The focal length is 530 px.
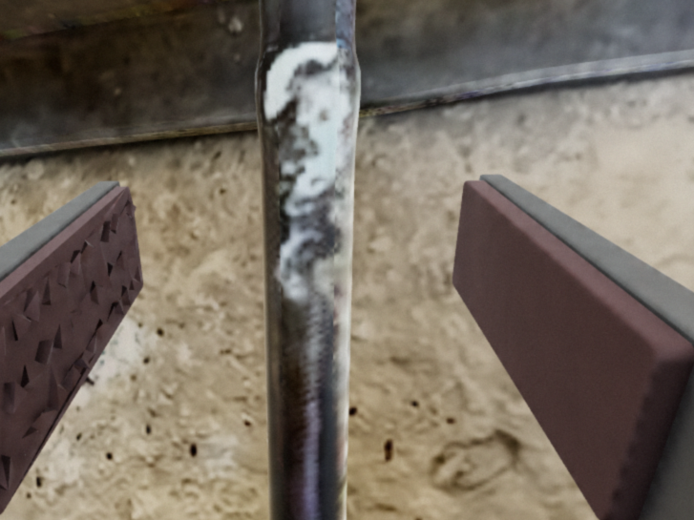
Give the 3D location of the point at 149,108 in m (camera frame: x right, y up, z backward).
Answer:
(-0.084, 0.064, -0.219)

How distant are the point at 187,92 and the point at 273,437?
148 millimetres

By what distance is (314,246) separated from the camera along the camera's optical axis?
121 mm

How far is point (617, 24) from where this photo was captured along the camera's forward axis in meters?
0.20

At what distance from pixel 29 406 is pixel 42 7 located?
0.21m

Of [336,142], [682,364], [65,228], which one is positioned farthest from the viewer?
[336,142]

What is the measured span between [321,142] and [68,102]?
16.5cm

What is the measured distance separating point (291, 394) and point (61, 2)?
0.18m

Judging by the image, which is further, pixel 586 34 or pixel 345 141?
pixel 586 34

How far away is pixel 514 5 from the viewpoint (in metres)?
0.20

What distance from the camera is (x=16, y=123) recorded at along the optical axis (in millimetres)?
227

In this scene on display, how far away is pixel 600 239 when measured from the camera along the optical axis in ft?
0.21

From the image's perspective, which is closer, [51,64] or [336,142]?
[336,142]

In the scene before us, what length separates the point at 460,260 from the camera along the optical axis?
0.10 m

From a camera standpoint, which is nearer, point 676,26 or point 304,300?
point 304,300

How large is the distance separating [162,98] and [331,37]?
0.13m

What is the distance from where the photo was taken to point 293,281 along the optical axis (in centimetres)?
12.3

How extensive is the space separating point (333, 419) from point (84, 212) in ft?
0.28

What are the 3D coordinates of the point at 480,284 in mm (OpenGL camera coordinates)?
(20, -4, -85)

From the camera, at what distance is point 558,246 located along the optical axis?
0.213ft

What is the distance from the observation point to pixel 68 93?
223mm

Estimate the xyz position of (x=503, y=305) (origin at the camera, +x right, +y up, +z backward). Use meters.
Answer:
(0.021, -0.006, -0.076)

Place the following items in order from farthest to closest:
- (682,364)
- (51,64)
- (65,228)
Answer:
(51,64), (65,228), (682,364)
